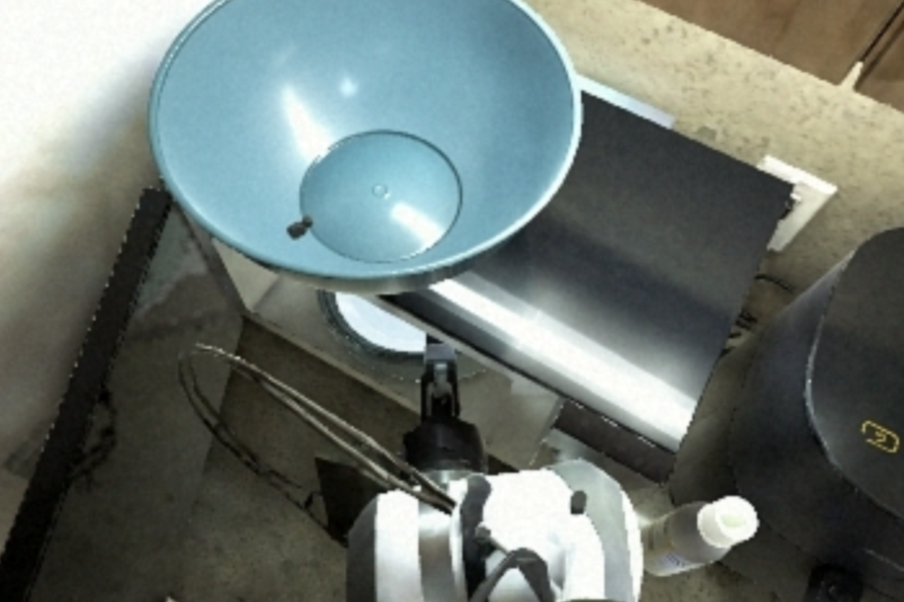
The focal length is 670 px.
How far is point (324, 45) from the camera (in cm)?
57.0
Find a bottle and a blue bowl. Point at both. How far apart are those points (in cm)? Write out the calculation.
Bottle: at (678, 541), depth ≈ 59.7 cm
Blue bowl: at (383, 138), depth ≈ 60.0 cm
Gap in the image plane ≈ 44.5 cm
Depth gap = 60.0 - 59.7 = 0.3 cm
Straight-line distance = √(gap in the image plane² + depth gap²) = √(44.5² + 0.3²) = 44.5 cm
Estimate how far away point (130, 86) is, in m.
0.54
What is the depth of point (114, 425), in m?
0.51
